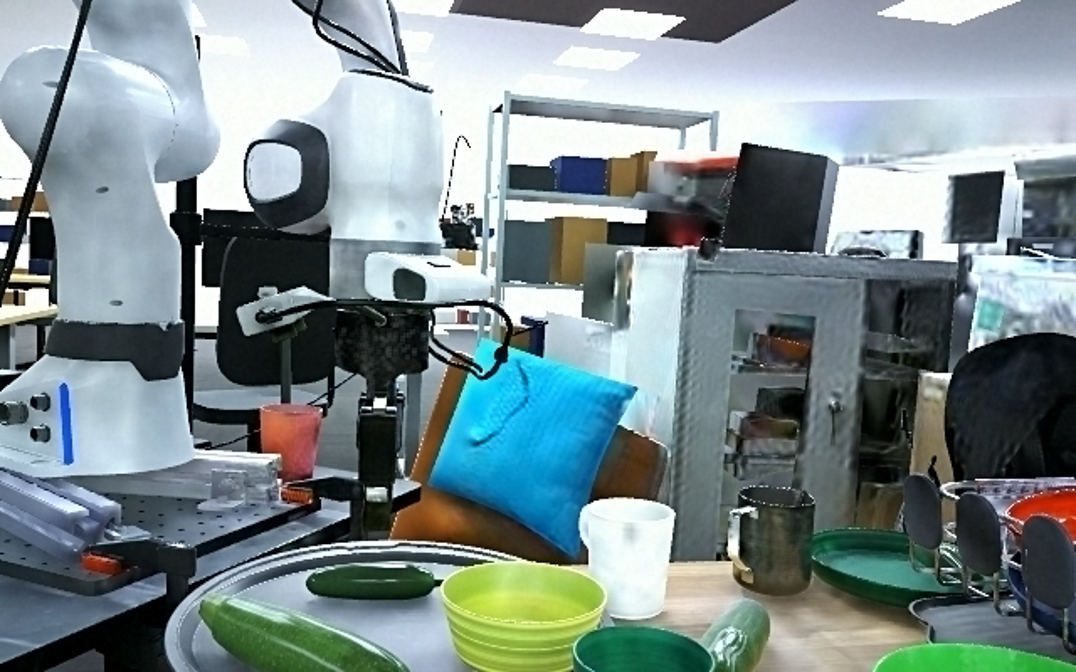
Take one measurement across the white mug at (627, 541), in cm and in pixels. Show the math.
Real size ≈ 10.6 cm
Edge pixels: (627, 499), (627, 619)
Size in the image = 619 − 499 = 120 px
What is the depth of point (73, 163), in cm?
77.9
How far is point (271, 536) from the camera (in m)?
0.883
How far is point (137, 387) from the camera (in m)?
0.850
